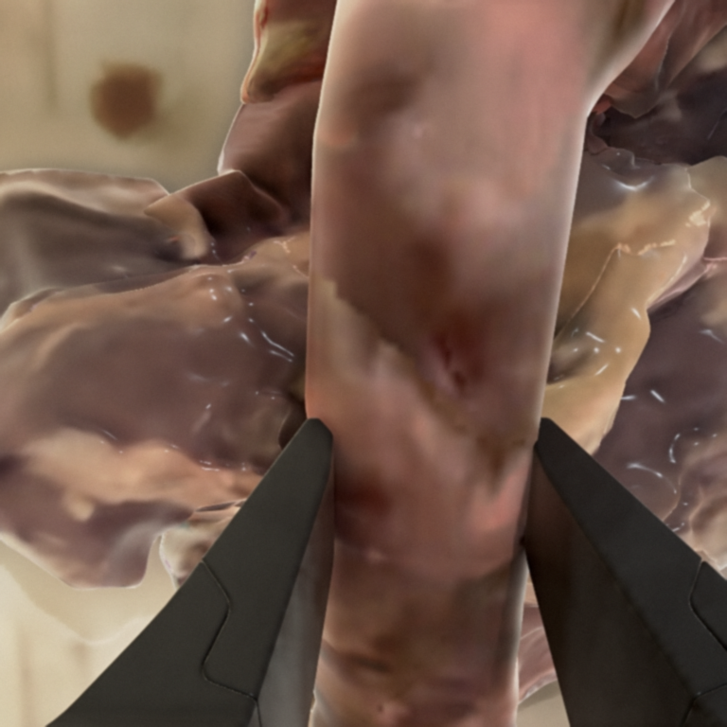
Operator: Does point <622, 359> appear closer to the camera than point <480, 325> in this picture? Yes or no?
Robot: no
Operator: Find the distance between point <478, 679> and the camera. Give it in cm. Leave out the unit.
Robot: 11.1
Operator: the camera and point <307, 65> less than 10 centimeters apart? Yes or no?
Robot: no
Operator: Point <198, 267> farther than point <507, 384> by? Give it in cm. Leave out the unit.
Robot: 8.3
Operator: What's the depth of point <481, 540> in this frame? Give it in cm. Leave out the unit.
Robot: 10.2
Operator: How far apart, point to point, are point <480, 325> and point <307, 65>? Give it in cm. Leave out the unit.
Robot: 11.8
